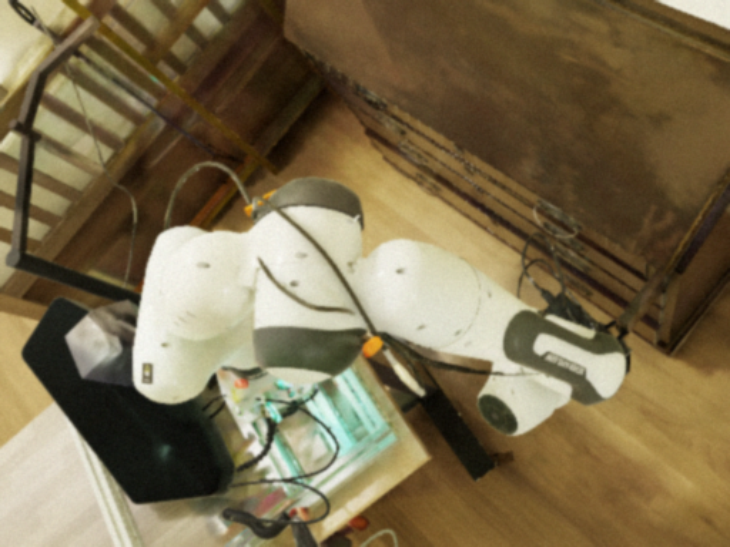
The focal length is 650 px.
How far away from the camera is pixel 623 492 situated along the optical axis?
1716 millimetres

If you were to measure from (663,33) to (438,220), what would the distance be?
123.3 cm

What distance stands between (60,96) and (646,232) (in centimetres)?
154.0

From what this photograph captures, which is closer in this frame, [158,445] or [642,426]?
[158,445]

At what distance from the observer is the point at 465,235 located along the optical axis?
2074mm

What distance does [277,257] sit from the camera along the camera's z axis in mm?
655

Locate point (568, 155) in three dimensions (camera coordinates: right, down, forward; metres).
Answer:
(0.339, -0.196, 1.090)

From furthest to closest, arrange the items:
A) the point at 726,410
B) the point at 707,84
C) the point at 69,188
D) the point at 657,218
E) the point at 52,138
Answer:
the point at 69,188, the point at 52,138, the point at 726,410, the point at 657,218, the point at 707,84

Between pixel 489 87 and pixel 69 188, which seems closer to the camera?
pixel 489 87

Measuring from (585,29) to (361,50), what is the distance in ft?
1.62

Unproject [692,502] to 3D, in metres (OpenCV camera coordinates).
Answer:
(0.828, 0.579, 1.653)

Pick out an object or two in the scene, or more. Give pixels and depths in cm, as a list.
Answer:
- dresser drawer (417, 168): 183.8 cm

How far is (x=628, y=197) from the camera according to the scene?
41.00 inches

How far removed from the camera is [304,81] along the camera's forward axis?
236.2cm

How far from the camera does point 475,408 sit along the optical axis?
1918 millimetres

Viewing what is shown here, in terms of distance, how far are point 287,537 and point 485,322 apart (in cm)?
70.6

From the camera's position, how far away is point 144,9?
1799mm

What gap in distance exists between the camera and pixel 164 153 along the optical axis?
2.12 m
